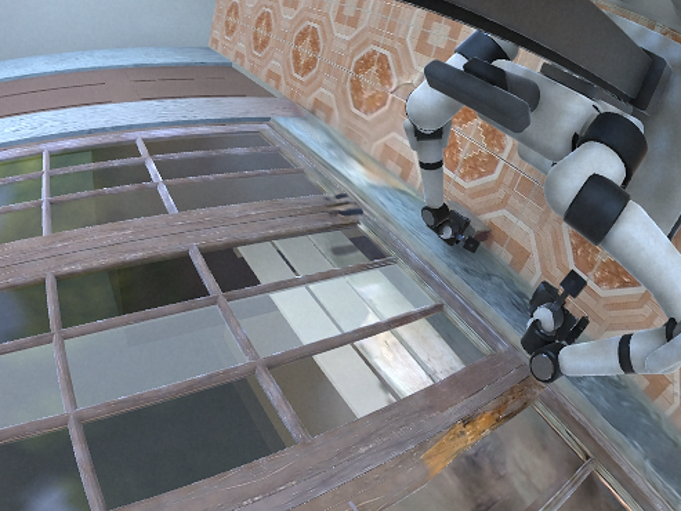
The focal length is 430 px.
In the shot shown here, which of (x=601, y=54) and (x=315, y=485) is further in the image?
(x=315, y=485)

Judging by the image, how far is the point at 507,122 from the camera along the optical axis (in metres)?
0.491

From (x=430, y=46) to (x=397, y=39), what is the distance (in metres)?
0.192

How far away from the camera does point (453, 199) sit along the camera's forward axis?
4.978ft

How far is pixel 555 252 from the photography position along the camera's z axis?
1.208 m

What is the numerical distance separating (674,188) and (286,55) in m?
2.133

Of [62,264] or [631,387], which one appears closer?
[62,264]

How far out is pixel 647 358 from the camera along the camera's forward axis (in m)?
0.497

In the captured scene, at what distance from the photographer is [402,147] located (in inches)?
66.39

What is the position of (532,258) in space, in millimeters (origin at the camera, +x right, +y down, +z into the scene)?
(610, 5, 1281)

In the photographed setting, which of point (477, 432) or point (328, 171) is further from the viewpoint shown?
point (328, 171)

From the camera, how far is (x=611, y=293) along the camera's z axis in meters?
1.067

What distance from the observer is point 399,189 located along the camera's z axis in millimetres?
1661

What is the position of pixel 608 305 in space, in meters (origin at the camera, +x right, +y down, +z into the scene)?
(0.775, 0.135, 1.077)

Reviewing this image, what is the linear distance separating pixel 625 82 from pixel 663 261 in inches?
16.37

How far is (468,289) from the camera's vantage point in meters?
1.227

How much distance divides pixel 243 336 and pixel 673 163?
1.029m

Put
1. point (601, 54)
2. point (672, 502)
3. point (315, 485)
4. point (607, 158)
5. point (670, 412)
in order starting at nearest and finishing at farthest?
point (607, 158)
point (601, 54)
point (315, 485)
point (672, 502)
point (670, 412)

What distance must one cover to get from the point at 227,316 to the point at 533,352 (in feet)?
2.158

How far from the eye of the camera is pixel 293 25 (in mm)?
2211

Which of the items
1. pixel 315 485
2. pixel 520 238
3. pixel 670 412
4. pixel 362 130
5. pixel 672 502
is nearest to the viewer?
pixel 315 485

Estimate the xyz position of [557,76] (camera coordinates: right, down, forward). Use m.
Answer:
(0.376, -0.319, 0.647)

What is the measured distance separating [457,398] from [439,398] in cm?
4.6
